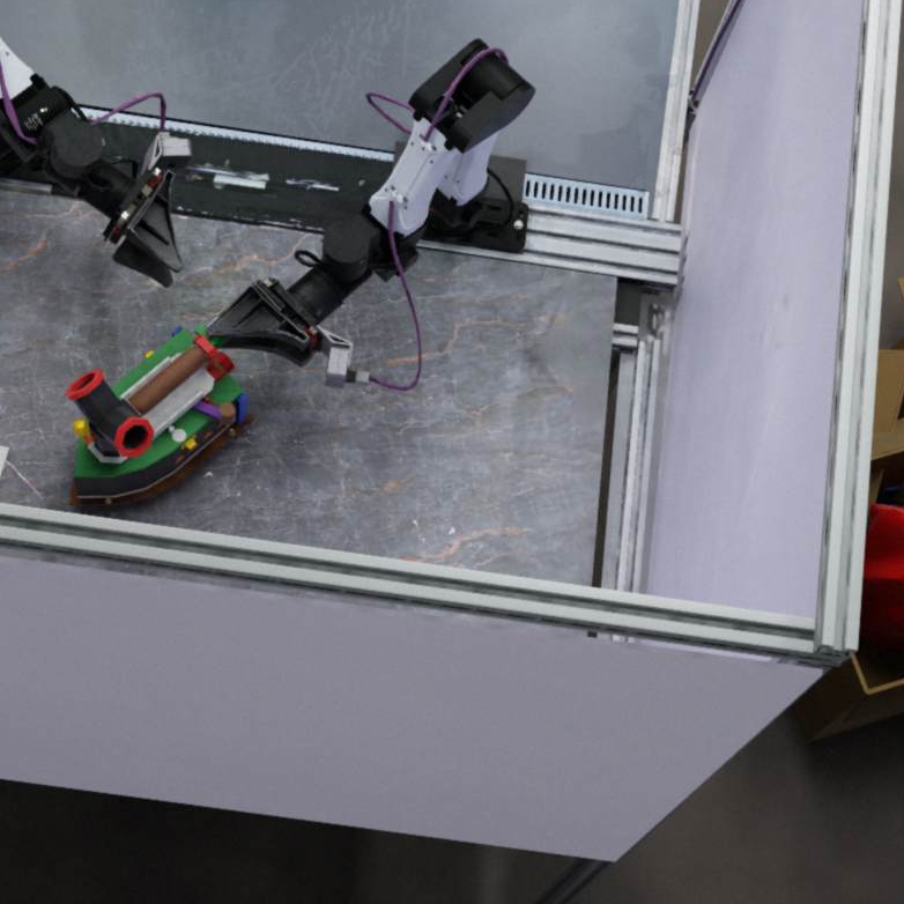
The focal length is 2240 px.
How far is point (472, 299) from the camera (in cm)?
296.1
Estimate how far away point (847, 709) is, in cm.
331.7
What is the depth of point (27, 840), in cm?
339.2
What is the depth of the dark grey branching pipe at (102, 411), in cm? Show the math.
Actual size ≈ 11.9 cm
Edge pixels: (74, 381), (141, 453)
Size in pixels = √((141 − 74)² + (453 − 381)²) = 98 px
Depth = focal length × actual size ÷ size in pixels = 2240 × 11.9 ÷ 98 = 272.0 cm
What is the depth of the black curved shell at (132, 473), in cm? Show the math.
Actual size ≈ 18.5 cm
Edge pixels: (77, 497), (213, 439)
Size in pixels = √((213 − 77)² + (497 − 439)²) = 148 px
Depth = focal length × actual size ÷ size in pixels = 2240 × 18.5 ÷ 148 = 280.0 cm
